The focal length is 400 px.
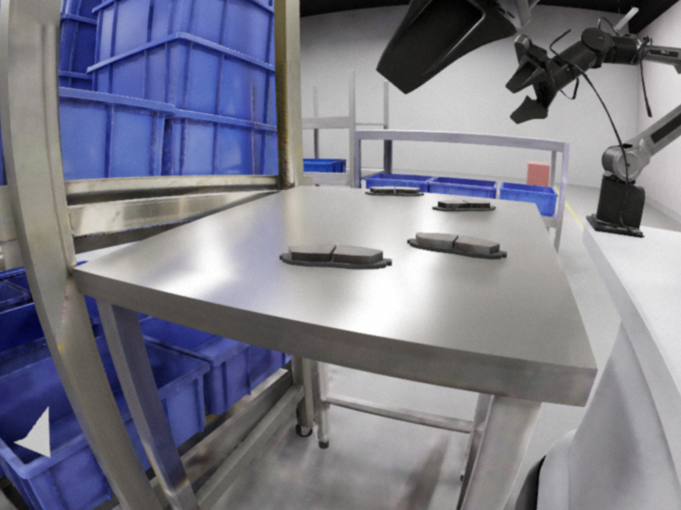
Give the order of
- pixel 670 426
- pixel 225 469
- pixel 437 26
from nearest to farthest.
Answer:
pixel 437 26 < pixel 670 426 < pixel 225 469

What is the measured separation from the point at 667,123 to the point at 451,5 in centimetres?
71.1

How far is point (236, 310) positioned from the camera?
12.67 inches

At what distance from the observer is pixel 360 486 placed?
1007 millimetres

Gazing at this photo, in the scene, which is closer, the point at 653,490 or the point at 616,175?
the point at 653,490

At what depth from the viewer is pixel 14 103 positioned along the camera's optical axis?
316 millimetres

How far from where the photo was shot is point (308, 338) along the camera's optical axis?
30.1cm

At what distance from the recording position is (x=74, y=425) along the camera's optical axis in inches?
30.08

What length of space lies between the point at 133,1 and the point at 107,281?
724 millimetres

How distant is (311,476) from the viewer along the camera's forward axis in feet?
3.437

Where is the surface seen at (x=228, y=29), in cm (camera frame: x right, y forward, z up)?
(-25.8, 80.8, 52.4)

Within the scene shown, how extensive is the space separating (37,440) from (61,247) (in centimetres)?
26.3

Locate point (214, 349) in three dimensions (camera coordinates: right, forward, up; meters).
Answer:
(-0.423, 1.278, -0.315)

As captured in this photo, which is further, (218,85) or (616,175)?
(218,85)

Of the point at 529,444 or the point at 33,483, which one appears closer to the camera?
the point at 33,483

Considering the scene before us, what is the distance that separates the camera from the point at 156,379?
0.905 meters

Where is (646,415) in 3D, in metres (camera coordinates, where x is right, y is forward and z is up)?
(0.392, 0.380, -0.203)

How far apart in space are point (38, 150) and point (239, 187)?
460mm

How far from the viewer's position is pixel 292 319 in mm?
302

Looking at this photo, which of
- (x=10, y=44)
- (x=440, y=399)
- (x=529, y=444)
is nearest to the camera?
(x=10, y=44)

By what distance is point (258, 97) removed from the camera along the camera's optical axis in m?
0.956

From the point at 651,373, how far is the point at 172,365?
0.920m

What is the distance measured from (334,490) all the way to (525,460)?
1.957ft
